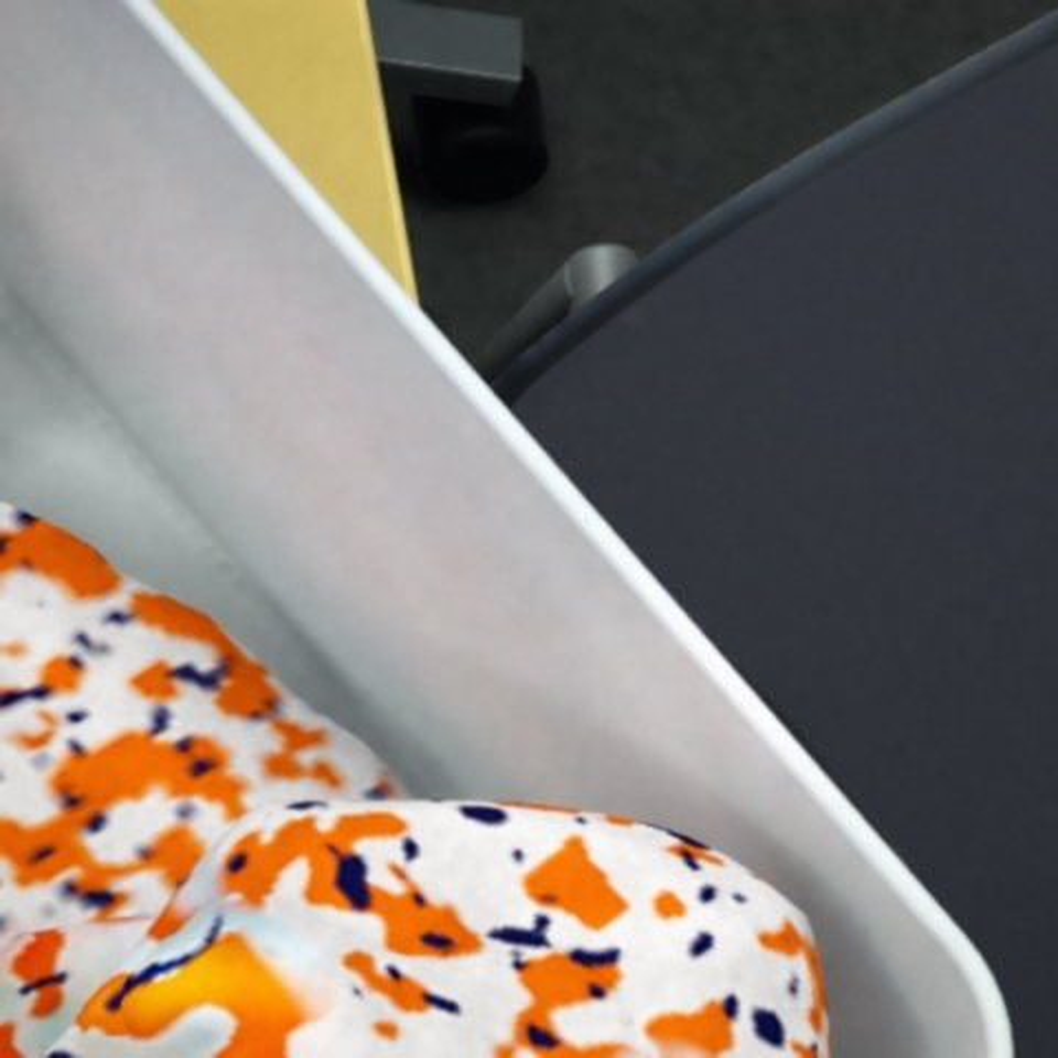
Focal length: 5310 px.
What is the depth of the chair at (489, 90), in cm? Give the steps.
True size ≈ 6.0 cm
Edge pixels: (410, 105), (539, 82)
Apparent size = √((539 - 410)² + (105 - 82)²) = 131 px
Depth = focal length × true size / apparent size = 5310 × 6.0 / 131 = 243.2 cm
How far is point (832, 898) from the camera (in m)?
0.995
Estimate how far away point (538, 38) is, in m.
2.474
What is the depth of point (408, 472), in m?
1.057
